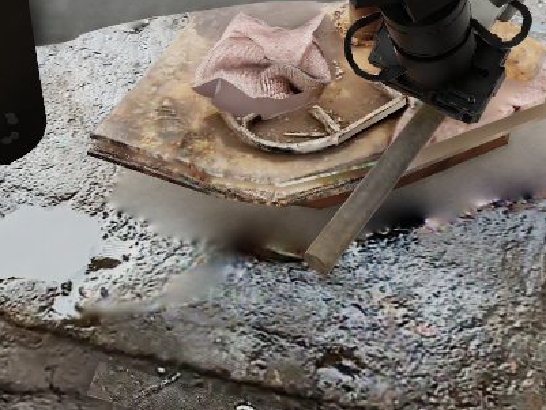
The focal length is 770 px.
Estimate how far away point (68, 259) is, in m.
0.715
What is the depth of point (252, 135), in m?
0.651
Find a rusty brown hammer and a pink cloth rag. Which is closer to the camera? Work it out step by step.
Rusty brown hammer: at (384, 183), depth ≈ 59.6 cm
Pink cloth rag: at (263, 74), depth ≈ 66.5 cm
Compare the depths: 59.6 < 66.5
Closer to the camera: rusty brown hammer
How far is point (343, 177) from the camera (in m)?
0.645
